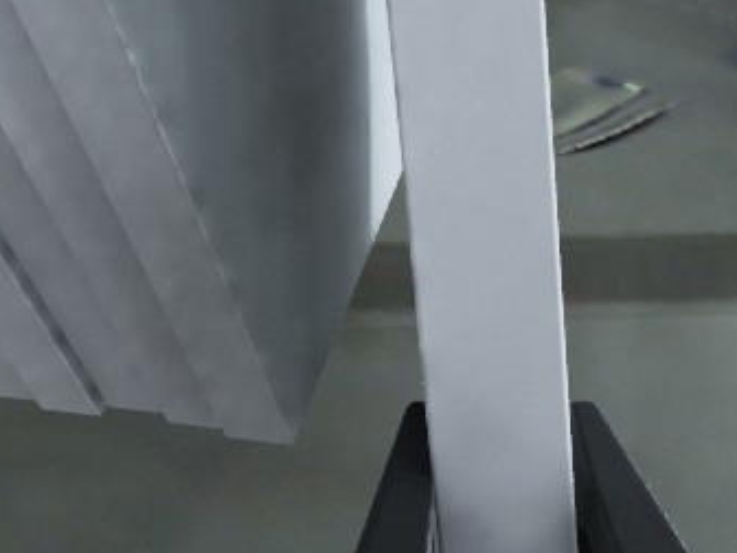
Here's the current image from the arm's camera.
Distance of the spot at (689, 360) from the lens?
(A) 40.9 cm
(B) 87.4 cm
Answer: (A)
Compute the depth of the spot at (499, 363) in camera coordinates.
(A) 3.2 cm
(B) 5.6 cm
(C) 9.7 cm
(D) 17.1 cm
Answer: (C)
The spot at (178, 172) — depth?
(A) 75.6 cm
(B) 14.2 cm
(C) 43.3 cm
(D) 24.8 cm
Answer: (B)
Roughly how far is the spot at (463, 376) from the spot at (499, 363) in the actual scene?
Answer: 0.4 cm
